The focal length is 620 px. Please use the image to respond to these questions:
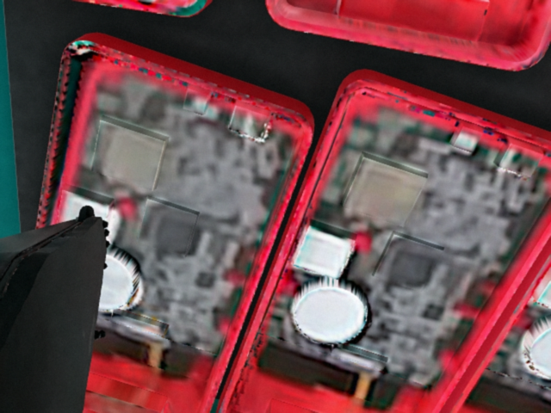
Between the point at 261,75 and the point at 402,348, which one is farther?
the point at 402,348

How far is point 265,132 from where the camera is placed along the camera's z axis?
15.6 centimetres

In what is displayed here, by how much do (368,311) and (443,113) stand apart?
0.06m

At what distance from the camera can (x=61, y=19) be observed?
157 mm

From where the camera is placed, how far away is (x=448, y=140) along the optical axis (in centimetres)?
15.2

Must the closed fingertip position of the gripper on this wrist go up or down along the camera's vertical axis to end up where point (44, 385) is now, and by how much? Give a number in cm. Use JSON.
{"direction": "down", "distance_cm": 1.9}

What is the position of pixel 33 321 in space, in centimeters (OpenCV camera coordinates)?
(-2.9, 1.4, 7.3)

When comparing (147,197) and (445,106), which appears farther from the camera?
(147,197)

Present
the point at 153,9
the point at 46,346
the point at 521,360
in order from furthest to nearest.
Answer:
the point at 521,360 → the point at 153,9 → the point at 46,346

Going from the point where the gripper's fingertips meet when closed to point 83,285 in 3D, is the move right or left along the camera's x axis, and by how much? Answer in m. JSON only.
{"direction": "left", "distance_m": 0.039}

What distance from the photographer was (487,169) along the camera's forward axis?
0.508ft

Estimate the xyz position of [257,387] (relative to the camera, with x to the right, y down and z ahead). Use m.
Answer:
(-0.006, 0.060, 0.203)

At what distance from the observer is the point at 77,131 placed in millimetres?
161

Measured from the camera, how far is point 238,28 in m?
0.15

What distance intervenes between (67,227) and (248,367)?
0.378ft

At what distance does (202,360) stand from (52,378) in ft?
0.40

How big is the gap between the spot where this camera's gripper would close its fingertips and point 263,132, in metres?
0.05

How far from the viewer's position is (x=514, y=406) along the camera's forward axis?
194mm

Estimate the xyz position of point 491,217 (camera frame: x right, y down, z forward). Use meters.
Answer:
(0.056, 0.003, 0.161)

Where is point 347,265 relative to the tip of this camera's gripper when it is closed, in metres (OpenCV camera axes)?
(0.010, 0.013, 0.063)

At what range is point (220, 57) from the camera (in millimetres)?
158

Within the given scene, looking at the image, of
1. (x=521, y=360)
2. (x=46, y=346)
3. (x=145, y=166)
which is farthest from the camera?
(x=521, y=360)

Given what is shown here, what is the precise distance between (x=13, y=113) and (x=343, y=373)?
125mm

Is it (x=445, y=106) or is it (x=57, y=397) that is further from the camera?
(x=445, y=106)

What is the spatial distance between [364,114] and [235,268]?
0.06 metres

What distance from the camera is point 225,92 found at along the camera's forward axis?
14.7 cm

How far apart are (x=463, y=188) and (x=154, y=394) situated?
0.404 ft
